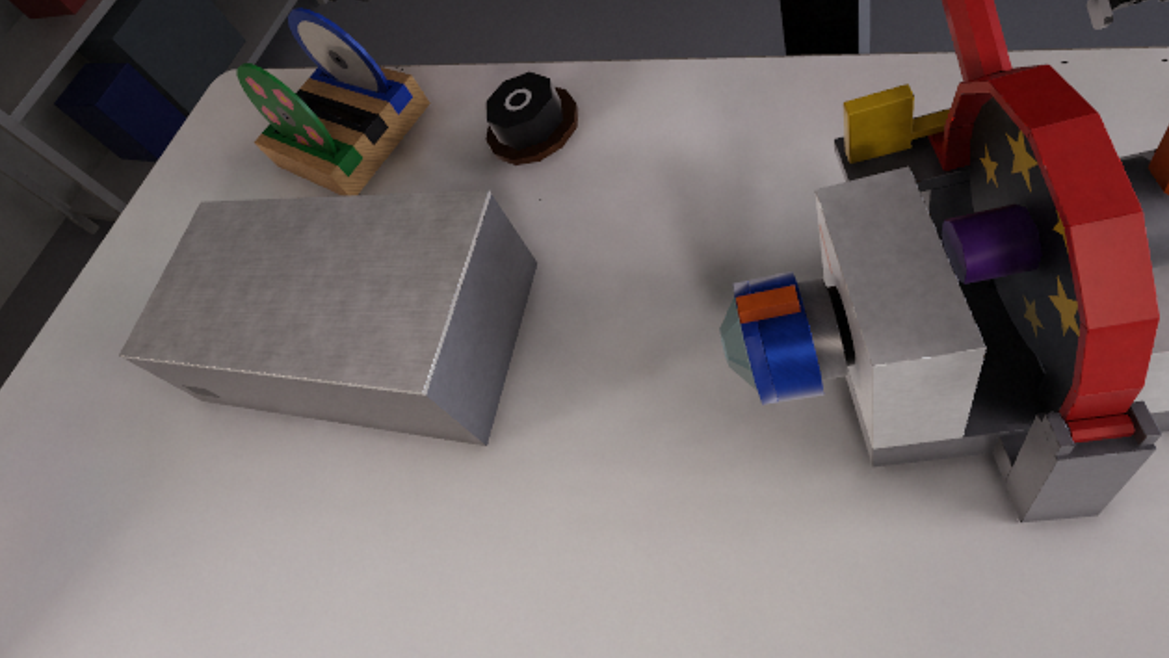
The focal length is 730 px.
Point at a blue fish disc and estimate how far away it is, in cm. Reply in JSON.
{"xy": [354, 69], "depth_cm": 71.1}
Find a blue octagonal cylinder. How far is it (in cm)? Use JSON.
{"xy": [779, 355], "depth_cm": 35.0}
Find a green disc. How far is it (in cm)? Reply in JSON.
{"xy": [303, 131], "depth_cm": 70.0}
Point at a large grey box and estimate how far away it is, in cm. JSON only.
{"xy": [283, 283], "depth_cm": 53.8}
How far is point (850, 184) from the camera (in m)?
0.346
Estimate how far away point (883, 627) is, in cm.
36.2
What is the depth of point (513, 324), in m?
0.537
